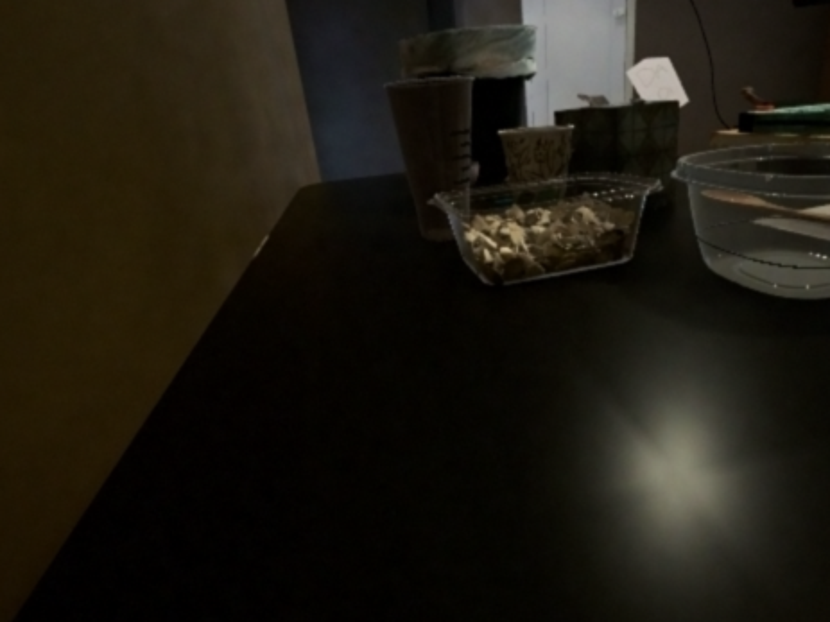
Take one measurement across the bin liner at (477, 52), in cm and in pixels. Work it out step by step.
Physical size ≈ 26.4 cm
Opposite edges: (399, 52), (535, 52)
Size in the image = 535 - 399 = 136 px
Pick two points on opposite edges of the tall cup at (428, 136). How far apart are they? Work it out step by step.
Physical size ≈ 17.2 cm
Opposite edges: (428, 79), (428, 240)
Size in the image = 240 - 79 = 161 px
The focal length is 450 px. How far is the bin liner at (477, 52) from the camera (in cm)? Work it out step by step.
Distance = focal length · physical size / size in the image = 450 · 26.4 / 136 = 87.4 cm
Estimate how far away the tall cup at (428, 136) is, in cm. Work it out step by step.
Distance = focal length · physical size / size in the image = 450 · 17.2 / 161 = 48.1 cm
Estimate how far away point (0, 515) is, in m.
0.159
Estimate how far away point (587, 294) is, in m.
0.350
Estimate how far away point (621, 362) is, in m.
0.257
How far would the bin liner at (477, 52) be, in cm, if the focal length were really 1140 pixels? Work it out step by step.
Distance = focal length · physical size / size in the image = 1140 · 26.4 / 136 = 221.3 cm
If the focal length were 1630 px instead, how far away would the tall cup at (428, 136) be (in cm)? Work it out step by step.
Distance = focal length · physical size / size in the image = 1630 · 17.2 / 161 = 174.1 cm
